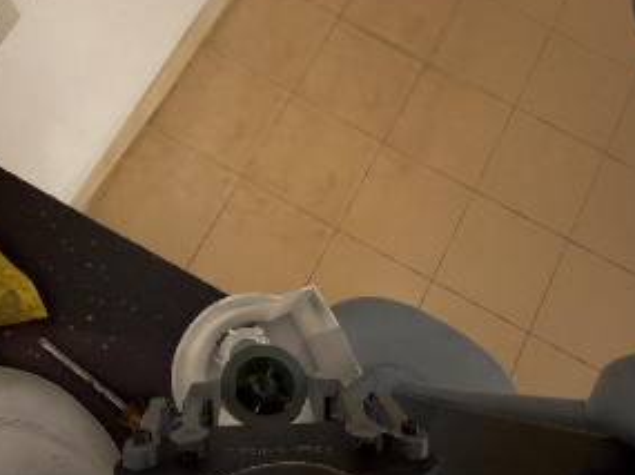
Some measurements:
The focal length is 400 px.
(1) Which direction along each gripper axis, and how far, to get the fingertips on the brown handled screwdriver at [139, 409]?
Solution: 10.1 cm left, 5.7 cm down and 10.7 cm forward
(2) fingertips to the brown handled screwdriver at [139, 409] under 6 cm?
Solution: no
